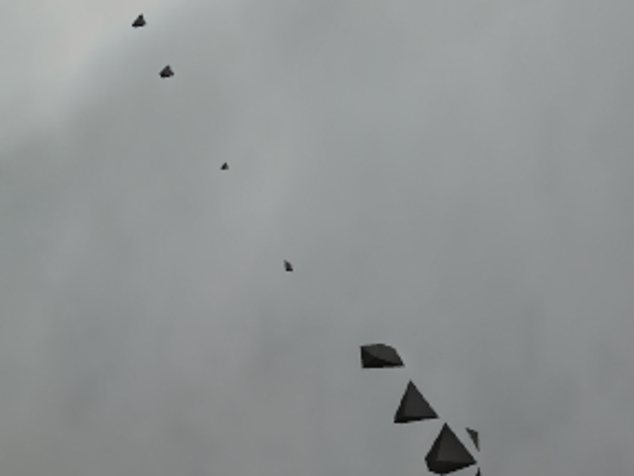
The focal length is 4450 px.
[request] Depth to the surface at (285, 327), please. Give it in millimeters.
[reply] Somewhere near 923 millimeters.
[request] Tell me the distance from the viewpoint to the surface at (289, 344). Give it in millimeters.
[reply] Looks like 922 millimeters.
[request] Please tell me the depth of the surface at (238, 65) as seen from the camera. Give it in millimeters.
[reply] Approximately 932 millimeters.
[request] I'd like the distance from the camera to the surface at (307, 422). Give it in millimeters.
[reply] The depth is 919 millimeters.
